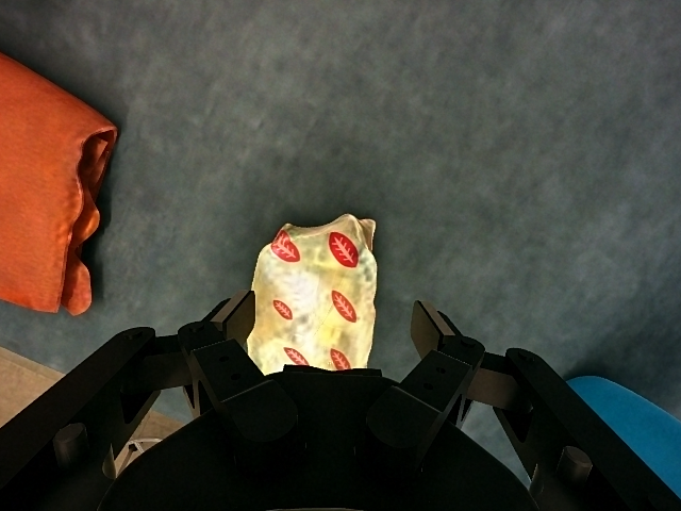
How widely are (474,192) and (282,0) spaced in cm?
15.2

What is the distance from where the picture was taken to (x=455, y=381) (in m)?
0.073

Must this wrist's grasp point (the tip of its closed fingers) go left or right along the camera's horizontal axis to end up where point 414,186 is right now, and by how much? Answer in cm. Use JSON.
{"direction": "right", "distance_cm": 5.0}

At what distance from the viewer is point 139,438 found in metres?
0.926

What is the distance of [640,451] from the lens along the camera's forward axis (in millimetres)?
152

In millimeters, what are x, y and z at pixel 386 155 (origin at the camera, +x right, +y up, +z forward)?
(28, 60, 164)

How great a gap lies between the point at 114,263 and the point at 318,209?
13.9cm

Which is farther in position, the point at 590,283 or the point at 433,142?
the point at 590,283

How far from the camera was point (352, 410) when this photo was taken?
69mm

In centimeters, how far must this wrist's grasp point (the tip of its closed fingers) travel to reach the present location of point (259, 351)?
5.5

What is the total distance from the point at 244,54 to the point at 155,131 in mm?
67

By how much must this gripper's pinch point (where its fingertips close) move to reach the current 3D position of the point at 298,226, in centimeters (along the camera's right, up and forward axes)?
(-2.4, 4.8, 2.2)

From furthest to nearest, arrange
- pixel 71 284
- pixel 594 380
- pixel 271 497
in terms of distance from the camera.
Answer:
1. pixel 594 380
2. pixel 71 284
3. pixel 271 497

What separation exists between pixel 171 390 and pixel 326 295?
0.153 meters

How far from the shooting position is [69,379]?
0.234 feet

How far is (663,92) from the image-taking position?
15.7cm

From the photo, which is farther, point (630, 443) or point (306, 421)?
point (630, 443)

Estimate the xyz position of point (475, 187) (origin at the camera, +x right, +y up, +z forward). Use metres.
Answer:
(0.085, 0.043, 0.170)

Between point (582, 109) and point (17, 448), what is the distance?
26.4 cm

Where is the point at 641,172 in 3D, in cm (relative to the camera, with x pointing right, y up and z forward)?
(19.0, 5.2, 16.9)

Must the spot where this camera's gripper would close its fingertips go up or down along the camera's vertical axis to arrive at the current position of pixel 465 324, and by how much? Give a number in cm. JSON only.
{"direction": "down", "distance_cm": 2.1}

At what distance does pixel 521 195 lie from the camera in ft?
0.562

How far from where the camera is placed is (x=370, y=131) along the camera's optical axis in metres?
0.160

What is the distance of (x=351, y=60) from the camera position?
150 millimetres

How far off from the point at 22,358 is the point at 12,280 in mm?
1404

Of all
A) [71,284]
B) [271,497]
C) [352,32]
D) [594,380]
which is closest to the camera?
[271,497]
